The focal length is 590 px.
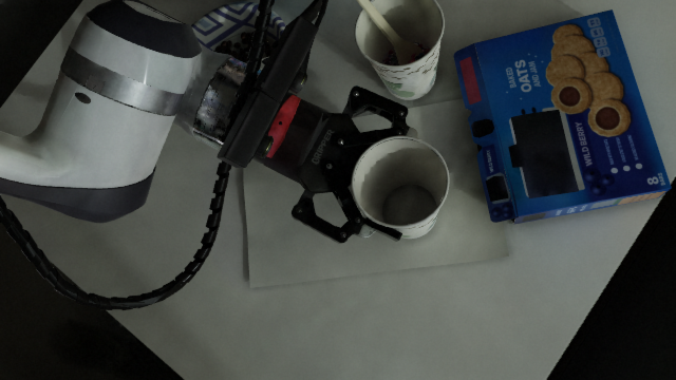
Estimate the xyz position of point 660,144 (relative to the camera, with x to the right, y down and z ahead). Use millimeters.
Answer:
(333, -47, 605)

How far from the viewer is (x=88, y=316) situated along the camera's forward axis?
5.034 feet

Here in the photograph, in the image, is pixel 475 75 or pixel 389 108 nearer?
pixel 389 108

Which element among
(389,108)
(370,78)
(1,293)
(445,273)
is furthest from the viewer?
(1,293)

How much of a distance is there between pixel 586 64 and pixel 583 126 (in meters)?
0.067

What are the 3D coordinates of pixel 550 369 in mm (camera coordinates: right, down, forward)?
(208, 176, 574)

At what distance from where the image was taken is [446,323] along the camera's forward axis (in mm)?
607

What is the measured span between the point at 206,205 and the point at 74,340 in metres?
1.046

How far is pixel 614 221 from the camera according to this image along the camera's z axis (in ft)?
1.955

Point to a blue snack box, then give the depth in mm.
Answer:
(540, 136), 592 mm

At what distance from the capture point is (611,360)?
79.8 centimetres

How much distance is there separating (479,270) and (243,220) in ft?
0.896

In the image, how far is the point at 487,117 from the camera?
0.612m

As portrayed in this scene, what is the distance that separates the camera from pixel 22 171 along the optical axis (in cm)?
42.6

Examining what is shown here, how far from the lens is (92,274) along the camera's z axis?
28.09 inches

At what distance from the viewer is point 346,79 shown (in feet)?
2.308

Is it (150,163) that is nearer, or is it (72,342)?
(150,163)

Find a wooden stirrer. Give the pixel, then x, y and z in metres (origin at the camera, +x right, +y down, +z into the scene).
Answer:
(401, 54), at (0.070, -0.149, 0.645)

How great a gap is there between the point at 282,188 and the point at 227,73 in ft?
0.613

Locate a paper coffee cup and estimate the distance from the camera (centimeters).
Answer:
[407, 188], 64.2 centimeters
